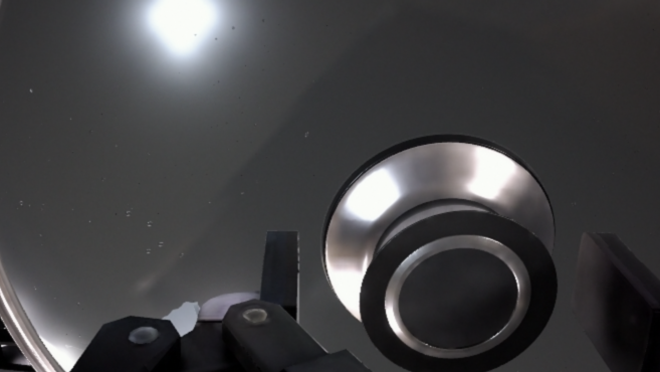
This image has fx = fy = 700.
<question>What is the Euclidean distance from the gripper fingertips to the spot at (480, 141), in cm? Leave out the unit.</question>
<answer>3.1</answer>
<question>How far left/right must the TCP travel to sit in line with the spot at (448, 140), in cm? Leave out the unit. Count right as positive.</question>
<answer>0.3</answer>
<question>how much to move the arm left or right and up or down so it lines up with the spot at (477, 151)
[cm] Leave out the unit. Use signs: + is right and up.</question>
<answer>1.0, 2.5</answer>
<question>vertical distance from gripper axis to the spot at (448, 140) (gripper frame), in cm? Leave out the unit. Positive means up.</question>
<answer>2.8</answer>
